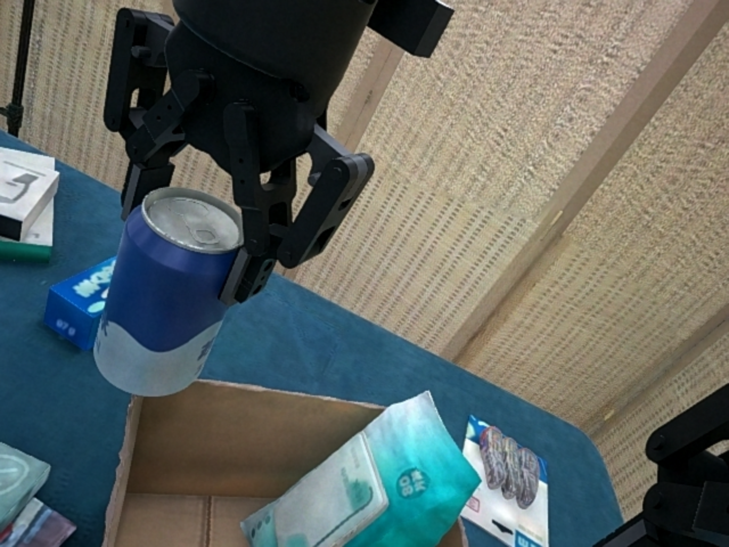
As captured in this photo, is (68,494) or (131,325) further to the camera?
(68,494)

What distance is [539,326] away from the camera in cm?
107.6

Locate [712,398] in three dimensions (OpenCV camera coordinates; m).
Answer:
(0.102, 0.036, 0.146)

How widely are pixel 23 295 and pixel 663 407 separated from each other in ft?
4.088

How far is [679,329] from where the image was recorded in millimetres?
1117

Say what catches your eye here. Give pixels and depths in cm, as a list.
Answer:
- drink can (161, 301): 24.9 cm

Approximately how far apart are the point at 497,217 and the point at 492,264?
9.8 cm

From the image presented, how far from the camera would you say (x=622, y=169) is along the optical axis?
881mm

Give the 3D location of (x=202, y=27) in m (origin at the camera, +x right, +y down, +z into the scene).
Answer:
(-0.059, -0.089, 0.181)

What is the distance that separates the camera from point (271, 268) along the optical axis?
257 mm

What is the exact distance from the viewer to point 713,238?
968 mm

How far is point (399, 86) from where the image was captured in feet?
3.551

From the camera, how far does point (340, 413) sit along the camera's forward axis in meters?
0.410

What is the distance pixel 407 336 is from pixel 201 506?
0.791m

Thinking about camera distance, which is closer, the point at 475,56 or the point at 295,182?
the point at 295,182

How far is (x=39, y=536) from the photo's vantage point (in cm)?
35.1

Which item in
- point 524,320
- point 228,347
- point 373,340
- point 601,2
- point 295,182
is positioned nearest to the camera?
point 295,182
